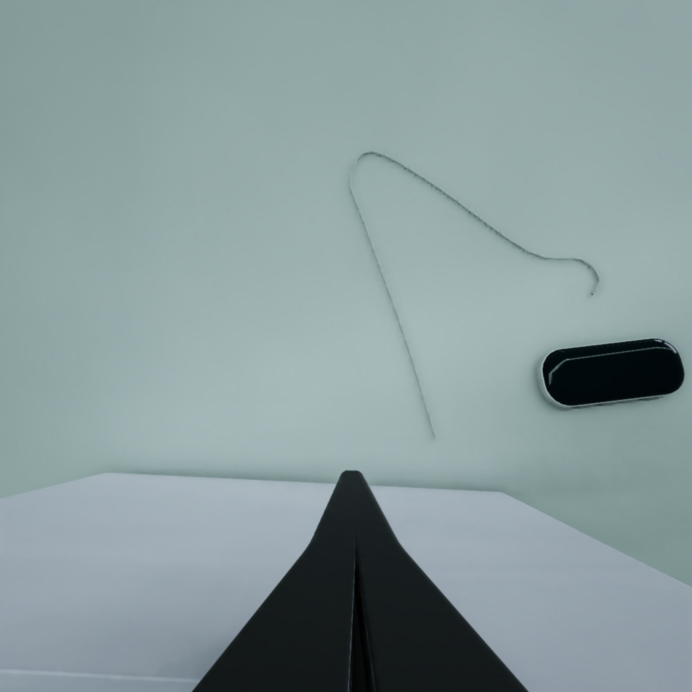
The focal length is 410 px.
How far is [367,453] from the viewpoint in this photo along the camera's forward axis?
343 mm

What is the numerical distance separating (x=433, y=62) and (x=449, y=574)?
0.47 m

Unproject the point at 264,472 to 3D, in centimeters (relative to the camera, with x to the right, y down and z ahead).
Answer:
(-6.7, 10.4, 34.0)

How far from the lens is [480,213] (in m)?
0.39

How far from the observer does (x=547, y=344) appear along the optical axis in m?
0.36

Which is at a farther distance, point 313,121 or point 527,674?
point 313,121

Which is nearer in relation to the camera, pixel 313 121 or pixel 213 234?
pixel 213 234

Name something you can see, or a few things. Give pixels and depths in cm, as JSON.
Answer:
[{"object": "small black remote", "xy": [592, 365], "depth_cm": 34.3}]

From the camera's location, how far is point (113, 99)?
413 mm

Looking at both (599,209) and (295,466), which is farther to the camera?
(599,209)

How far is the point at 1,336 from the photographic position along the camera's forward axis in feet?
1.19

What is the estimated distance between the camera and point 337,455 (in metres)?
0.34

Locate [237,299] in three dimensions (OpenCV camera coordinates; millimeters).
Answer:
(-97, -42, 370)

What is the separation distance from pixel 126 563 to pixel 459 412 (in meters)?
0.27

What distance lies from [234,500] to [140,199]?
29.9cm

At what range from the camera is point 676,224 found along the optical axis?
1.270 ft

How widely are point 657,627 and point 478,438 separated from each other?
232mm

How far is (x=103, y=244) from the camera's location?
14.99 inches
